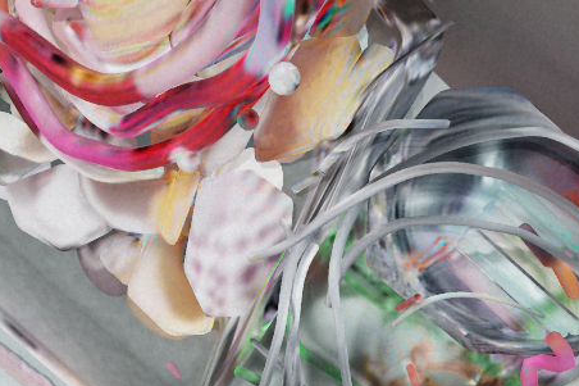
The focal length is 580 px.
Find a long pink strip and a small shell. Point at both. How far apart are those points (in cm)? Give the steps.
Long pink strip: at (4, 362), depth: about 24.9 cm
Small shell: at (54, 201), depth: about 22.6 cm
Offset in the image plane: about 7.3 cm
Depth offset = 24.9 - 22.6 = 2.3 cm
Total distance = sqrt(offset in the image plane^2 + depth offset^2) = sqrt(7.3^2 + 2.3^2) = 7.7 cm
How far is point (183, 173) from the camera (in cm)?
22.2
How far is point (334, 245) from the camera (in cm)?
17.8
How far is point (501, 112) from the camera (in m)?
0.198
